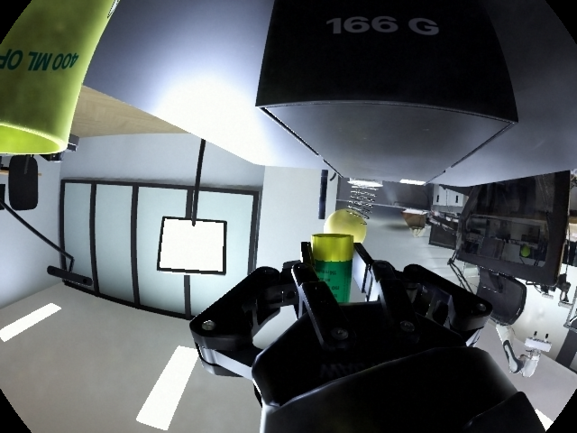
Please report the distance between the fingertips and the spring-mounted yellow ball located at (x=343, y=219). In centimetres, please. Round it. 20
